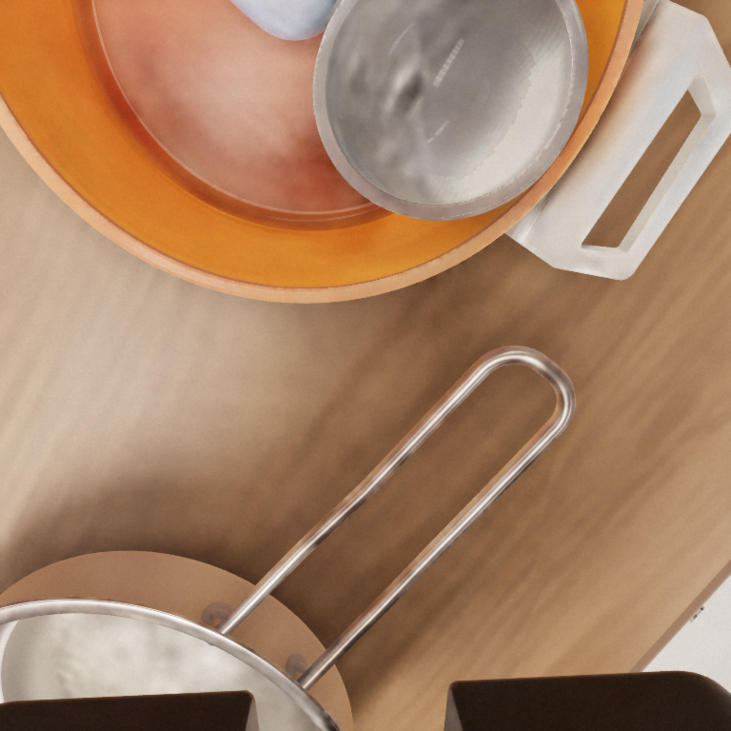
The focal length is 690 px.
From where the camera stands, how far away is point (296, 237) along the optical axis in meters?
0.120

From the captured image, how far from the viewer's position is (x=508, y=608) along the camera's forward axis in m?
0.166

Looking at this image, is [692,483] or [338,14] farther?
[692,483]

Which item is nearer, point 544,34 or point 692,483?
point 544,34

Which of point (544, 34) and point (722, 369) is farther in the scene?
point (722, 369)

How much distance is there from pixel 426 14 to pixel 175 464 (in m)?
0.100

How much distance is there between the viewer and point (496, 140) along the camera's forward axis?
0.101 m

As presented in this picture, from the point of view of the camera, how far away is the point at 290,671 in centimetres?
12.3

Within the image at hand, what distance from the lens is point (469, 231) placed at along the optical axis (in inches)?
3.80

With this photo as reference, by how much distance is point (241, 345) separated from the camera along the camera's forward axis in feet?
0.458

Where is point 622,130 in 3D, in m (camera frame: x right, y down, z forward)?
(0.034, -0.031, 0.090)

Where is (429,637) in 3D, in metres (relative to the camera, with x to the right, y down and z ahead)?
(0.016, 0.067, 0.168)

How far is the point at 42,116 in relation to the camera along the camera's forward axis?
9.3 cm

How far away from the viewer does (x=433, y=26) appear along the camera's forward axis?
9.9 cm

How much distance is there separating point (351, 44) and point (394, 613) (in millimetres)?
126

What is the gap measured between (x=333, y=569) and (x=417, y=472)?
1.23 inches

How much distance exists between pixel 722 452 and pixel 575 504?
3.5cm
